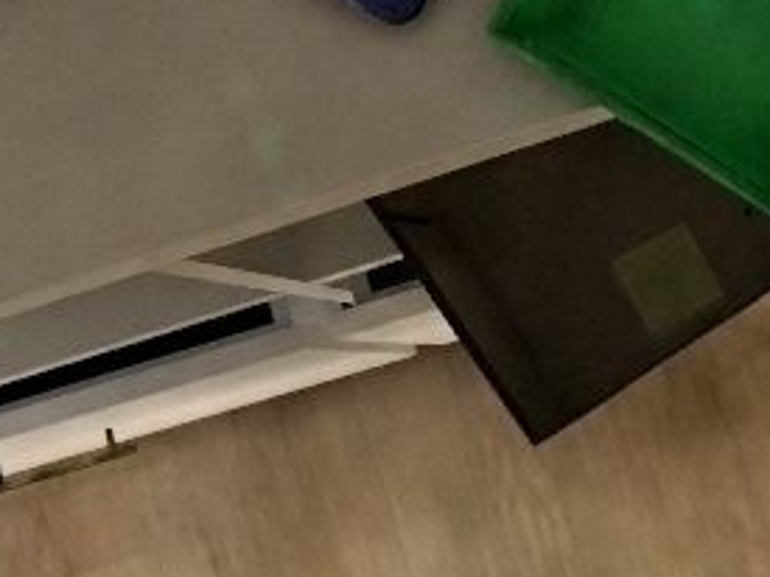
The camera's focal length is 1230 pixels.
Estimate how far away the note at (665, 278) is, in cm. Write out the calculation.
Physical size: about 4.7 cm
Edge pixels: (632, 296), (705, 258)
Apparent size = sqrt((705 - 632)^2 + (296 - 258)^2) = 82 px
Depth = focal length * physical size / apparent size = 1230 * 4.7 / 82 = 70.5 cm
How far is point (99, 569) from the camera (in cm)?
117.5
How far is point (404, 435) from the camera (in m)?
1.136
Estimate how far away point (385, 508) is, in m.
1.130
